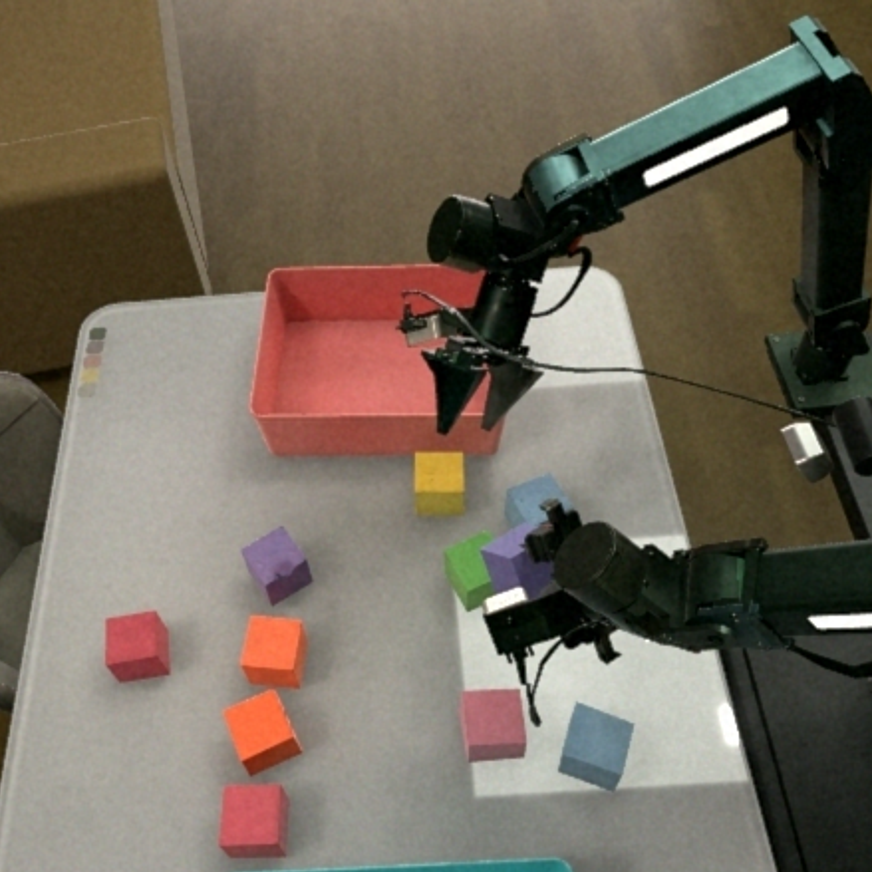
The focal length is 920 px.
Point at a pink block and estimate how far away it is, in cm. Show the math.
Pixel: (497, 710)
Edge pixels: (489, 689), (496, 760)
Size in the image = √((496 − 489)² + (760 − 689)²) = 71 px
Real size ≈ 7.8 cm
Depth = focal length × real size ÷ size in the image = 920 × 7.8 ÷ 71 = 101.1 cm
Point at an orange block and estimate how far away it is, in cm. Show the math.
Pixel: (257, 726)
Edge pixels: (246, 699), (275, 764)
Size in the image = √((275 − 246)² + (764 − 699)²) = 71 px
Real size ≈ 7.7 cm
Depth = focal length × real size ÷ size in the image = 920 × 7.7 ÷ 71 = 99.8 cm
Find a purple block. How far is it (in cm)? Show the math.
Pixel: (275, 553)
Edge pixels: (261, 538), (294, 593)
Size in the image = √((294 − 261)² + (593 − 538)²) = 64 px
Real size ≈ 7.9 cm
Depth = focal length × real size ÷ size in the image = 920 × 7.9 ÷ 64 = 113.6 cm
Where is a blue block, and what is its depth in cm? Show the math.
Pixel: (594, 747)
Edge pixels: (584, 782), (607, 713)
Size in the image = √((607 − 584)² + (782 − 713)²) = 73 px
Real size ≈ 7.9 cm
Depth = focal length × real size ÷ size in the image = 920 × 7.9 ÷ 73 = 99.6 cm
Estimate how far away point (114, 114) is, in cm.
222.0
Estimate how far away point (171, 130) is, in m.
2.198
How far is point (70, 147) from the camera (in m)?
1.911
